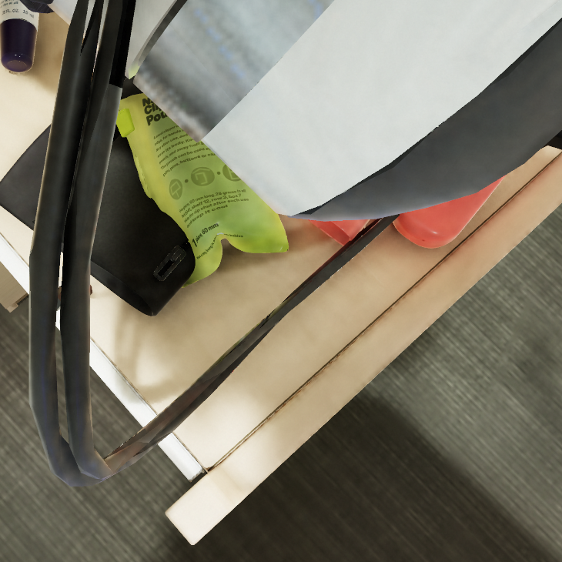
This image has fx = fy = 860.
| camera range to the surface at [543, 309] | 1153 mm |
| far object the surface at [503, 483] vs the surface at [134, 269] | the surface at [503, 483] |
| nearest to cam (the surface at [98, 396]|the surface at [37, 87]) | the surface at [37, 87] |
